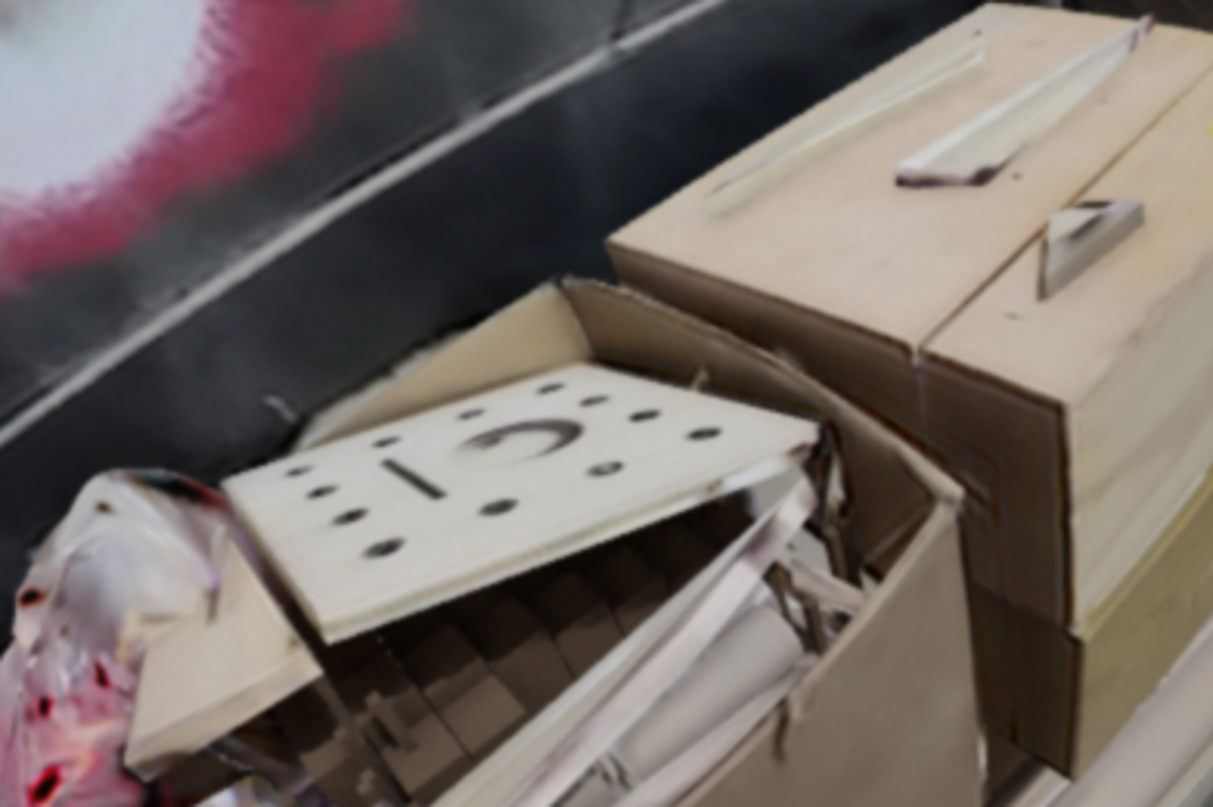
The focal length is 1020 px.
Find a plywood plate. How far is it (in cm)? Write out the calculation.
Location: (559, 451)
Opposite edges: (267, 564), (744, 405)
Span in pixels = √((744 - 267)² + (564 - 405)²) = 503 px
Actual span ≈ 14.9 cm
Depth = focal length × actual span / span in pixels = 1020 × 14.9 / 503 = 30.2 cm
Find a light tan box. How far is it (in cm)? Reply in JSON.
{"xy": [1133, 398], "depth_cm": 24.0}
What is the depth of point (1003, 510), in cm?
27.0
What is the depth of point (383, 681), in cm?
28.2
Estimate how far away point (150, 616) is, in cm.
28.5
